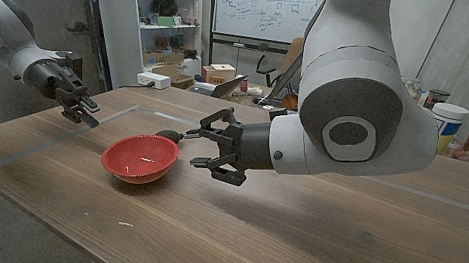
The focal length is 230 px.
Exceeds 70 mm in width: the red bowl? Write 1 for yes and 0 for no. 1
Checking: how far is the red bowl at <118, 157> from the white box at <150, 77>? About 606 mm.
which is deeper the red bowl or the white box at <150, 77> The white box.
